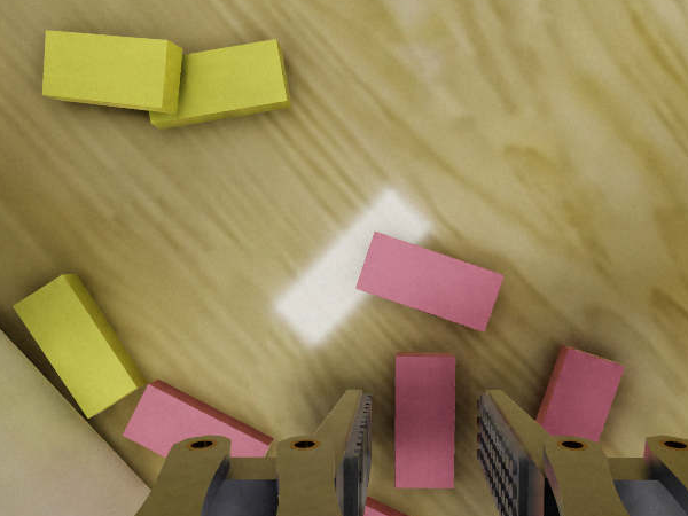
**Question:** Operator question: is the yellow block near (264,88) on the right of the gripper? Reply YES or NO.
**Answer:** NO.

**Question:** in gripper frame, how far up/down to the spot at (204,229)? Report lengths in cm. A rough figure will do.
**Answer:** Up by 6cm.

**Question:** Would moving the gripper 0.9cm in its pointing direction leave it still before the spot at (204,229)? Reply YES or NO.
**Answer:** YES.

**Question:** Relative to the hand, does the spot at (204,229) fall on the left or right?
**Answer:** Left.

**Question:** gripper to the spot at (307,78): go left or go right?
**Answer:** Left.

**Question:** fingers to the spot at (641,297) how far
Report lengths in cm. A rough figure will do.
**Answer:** 9cm.

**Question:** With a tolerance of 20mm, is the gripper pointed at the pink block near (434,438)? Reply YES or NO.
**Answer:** YES.

